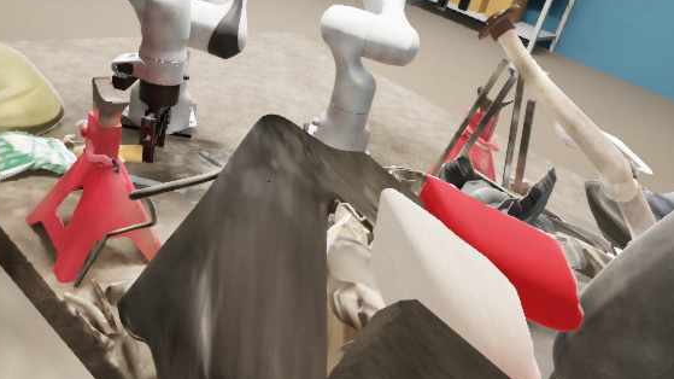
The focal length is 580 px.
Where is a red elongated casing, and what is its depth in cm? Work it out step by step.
Location: (486, 231)
Endpoints: (455, 187), (582, 322)
Apparent size = √((582 − 455)² + (322 − 187)²) = 185 px
True size ≈ 15.8 cm
Distance = focal length × true size ÷ apparent size = 580 × 15.8 ÷ 185 = 49.5 cm
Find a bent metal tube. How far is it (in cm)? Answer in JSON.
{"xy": [195, 181], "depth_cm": 79.3}
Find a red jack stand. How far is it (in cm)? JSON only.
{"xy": [110, 210], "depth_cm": 96.4}
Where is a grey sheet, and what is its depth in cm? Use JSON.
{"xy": [205, 287], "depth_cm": 74.3}
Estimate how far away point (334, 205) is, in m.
1.306
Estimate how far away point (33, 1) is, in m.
2.069
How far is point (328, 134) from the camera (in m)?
1.550
